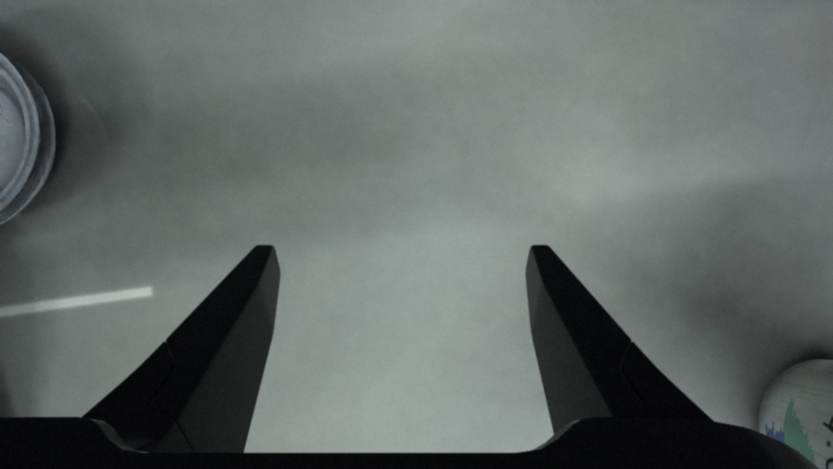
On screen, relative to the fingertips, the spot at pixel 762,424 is lower.
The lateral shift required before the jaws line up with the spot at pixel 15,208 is 7.1 inches to the left.
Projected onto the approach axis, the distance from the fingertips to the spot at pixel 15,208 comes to 4.0 inches.
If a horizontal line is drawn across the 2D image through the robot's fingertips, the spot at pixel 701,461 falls below it.
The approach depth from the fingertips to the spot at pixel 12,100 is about 5.5 inches.
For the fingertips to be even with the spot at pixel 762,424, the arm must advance 1.4 inches.
